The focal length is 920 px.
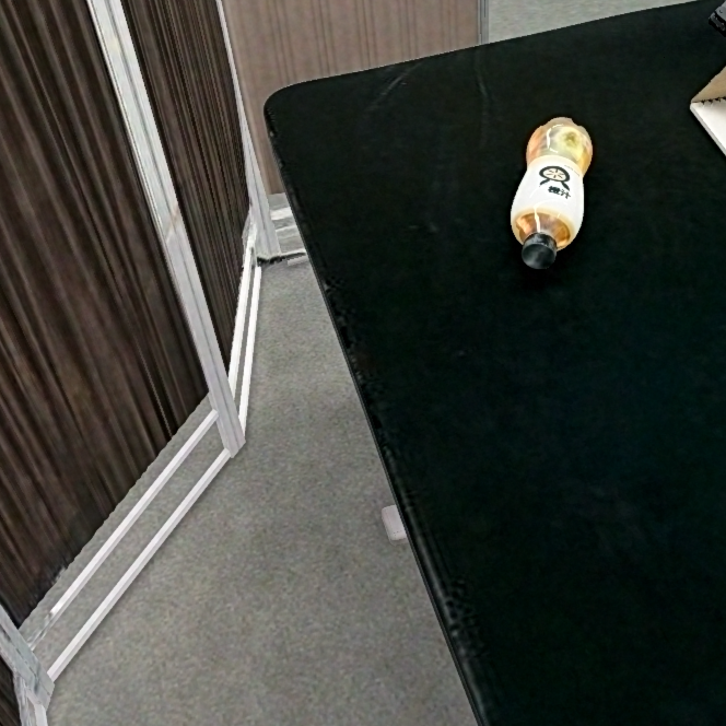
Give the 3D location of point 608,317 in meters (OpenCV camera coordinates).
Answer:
(0.222, -0.041, 0.838)

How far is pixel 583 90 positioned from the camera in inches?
44.78

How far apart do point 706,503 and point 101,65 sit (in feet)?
3.008

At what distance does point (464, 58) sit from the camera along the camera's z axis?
1231 millimetres

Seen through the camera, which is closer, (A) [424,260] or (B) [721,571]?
(B) [721,571]

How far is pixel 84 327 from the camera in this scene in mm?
1288

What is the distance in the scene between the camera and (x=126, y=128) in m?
1.258

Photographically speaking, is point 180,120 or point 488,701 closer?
point 488,701

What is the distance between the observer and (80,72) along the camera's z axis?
115.8 centimetres

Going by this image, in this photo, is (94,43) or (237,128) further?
(237,128)

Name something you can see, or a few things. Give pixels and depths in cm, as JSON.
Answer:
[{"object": "orange drink bottle", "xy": [546, 199], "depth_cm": 86.7}]

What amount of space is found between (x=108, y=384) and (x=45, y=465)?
152 millimetres

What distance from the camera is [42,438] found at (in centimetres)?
126.9

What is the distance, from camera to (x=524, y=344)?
0.824 m

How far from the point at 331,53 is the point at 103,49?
29.44 inches

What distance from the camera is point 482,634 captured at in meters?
0.624

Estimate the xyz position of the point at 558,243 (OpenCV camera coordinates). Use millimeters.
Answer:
(184, -113, 873)

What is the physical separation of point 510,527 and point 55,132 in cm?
79.2
